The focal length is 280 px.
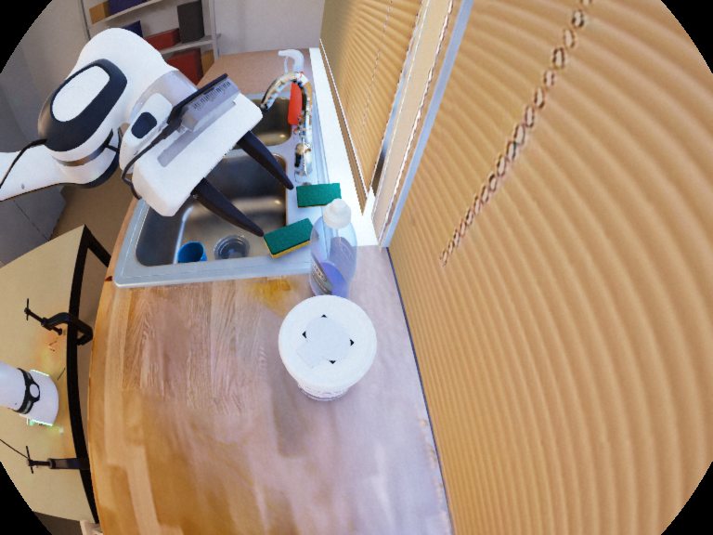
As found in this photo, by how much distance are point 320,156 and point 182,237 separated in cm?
50.6

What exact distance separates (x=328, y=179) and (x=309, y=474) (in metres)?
0.652

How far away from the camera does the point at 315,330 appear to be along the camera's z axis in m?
0.286

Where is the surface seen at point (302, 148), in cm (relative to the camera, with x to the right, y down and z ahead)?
(-13.2, -29.0, 62.9)

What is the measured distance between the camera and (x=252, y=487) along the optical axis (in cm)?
33.3

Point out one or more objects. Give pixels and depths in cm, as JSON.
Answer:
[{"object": "dish soap bottle", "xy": [327, 265], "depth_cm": 38.7}, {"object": "faucet spout", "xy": [282, 83], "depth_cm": 55.9}, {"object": "faucet handle", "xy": [302, 164], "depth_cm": 66.4}]

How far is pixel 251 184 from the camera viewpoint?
0.814 m

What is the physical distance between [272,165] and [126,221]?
0.537 m

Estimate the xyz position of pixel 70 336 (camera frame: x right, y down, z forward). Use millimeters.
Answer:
(-838, 202, 490)

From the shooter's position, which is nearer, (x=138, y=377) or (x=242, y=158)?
(x=138, y=377)

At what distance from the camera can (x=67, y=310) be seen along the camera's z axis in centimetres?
51.3

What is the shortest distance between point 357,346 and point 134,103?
1.204 ft

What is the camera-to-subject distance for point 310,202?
0.620 m

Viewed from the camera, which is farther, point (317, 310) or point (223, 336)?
point (223, 336)

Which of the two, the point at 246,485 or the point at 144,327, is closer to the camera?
the point at 246,485

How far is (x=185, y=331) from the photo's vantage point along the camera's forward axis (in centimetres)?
45.2

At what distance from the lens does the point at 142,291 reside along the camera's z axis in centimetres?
47.5

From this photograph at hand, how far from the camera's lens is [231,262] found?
0.538 meters
